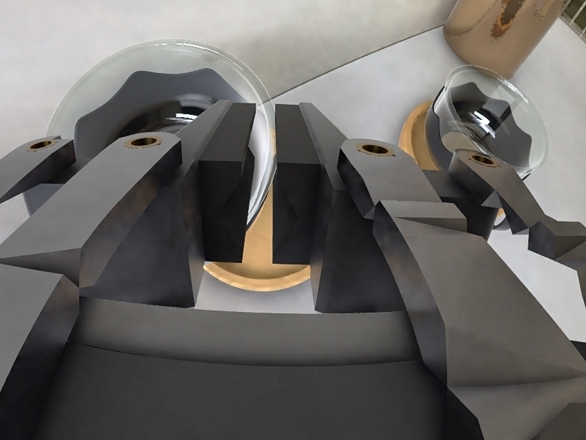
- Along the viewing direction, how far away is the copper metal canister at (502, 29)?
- 211 mm
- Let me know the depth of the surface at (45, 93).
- 107 mm
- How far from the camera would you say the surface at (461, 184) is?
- 48 mm
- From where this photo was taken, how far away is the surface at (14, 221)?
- 146 mm
